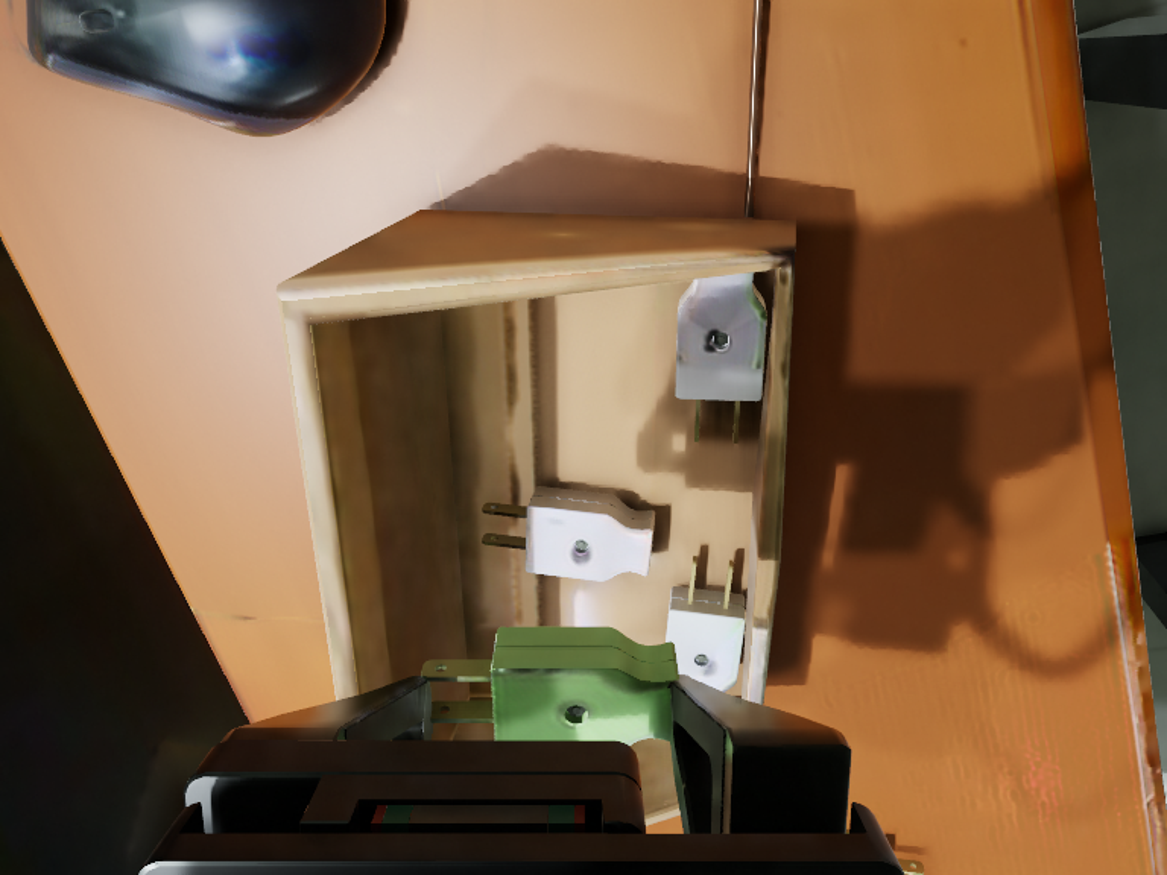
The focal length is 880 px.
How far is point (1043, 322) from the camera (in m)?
0.285
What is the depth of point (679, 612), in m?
0.311
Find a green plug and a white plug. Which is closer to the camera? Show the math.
Green plug: at (611, 685), depth ≈ 20.4 cm
White plug: at (649, 514), depth ≈ 31.1 cm
Comparison: 20.4 < 31.1
Closer: green plug
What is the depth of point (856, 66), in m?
0.264
